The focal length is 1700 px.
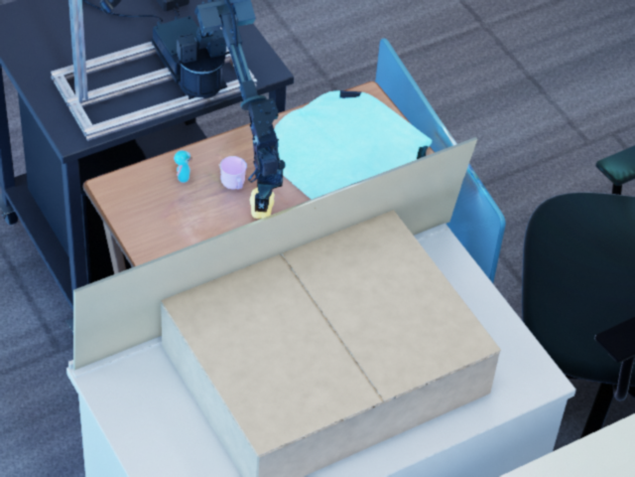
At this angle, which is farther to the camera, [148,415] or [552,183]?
[552,183]

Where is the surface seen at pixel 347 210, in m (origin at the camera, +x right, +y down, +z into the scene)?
(0.057, -0.053, 3.205)

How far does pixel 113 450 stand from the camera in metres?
3.063

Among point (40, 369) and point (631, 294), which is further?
point (40, 369)

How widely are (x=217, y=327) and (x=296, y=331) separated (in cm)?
14.2

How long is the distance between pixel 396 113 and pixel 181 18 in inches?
19.74

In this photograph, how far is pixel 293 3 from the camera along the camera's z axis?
475.4cm

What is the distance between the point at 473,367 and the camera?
3080 mm

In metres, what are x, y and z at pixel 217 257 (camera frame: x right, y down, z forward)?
(-0.182, 0.035, 3.100)

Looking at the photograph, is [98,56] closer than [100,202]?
No

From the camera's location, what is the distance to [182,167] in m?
3.316

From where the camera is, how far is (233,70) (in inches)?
141.38

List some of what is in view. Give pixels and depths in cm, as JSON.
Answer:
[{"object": "shipping box", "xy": [363, 322], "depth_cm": 311.1}, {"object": "purple cup", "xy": [229, 168], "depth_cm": 335.3}, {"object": "thin upright panel", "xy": [126, 297], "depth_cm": 304.8}]

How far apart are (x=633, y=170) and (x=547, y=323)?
370mm

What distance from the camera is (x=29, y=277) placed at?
4061mm

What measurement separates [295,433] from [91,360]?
1.500ft

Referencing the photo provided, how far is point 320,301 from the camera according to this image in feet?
10.294

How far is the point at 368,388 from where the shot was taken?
3.016 m
